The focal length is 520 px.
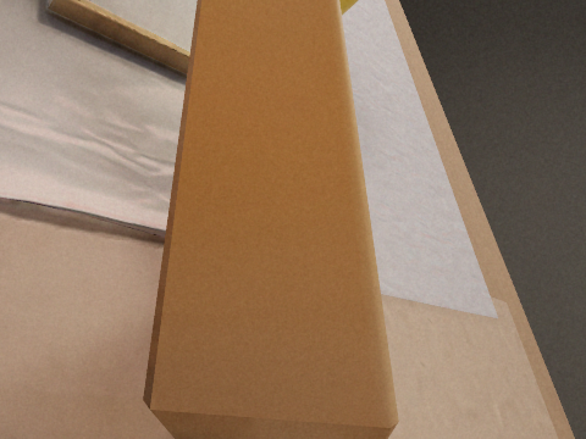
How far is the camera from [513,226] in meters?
1.912

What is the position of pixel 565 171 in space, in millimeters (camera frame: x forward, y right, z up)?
(1825, 937, 166)

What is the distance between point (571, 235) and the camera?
176.0 cm

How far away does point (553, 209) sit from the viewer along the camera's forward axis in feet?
5.985

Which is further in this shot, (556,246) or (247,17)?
(556,246)

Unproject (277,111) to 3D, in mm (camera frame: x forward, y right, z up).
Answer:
(49, -1, 10)

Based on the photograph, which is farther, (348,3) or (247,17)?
(348,3)

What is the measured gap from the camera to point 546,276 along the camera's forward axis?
1788mm

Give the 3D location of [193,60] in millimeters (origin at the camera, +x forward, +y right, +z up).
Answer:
(53, -10, 16)

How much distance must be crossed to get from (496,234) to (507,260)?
0.350 feet

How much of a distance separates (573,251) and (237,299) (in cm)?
194.5

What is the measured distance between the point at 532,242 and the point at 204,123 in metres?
1.991

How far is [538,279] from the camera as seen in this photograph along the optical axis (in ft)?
5.912

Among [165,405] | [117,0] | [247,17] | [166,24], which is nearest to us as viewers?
[165,405]

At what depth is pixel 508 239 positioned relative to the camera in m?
1.913

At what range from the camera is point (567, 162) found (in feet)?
6.002

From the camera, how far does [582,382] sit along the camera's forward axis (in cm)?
163.4

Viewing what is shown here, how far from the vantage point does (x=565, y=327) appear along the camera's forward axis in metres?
1.706

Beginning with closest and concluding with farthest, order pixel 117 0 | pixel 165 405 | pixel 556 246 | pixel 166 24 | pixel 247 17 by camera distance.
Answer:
pixel 165 405 → pixel 247 17 → pixel 117 0 → pixel 166 24 → pixel 556 246

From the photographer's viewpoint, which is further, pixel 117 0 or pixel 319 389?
pixel 117 0

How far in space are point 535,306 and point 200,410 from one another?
1961 millimetres

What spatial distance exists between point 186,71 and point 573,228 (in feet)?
5.616
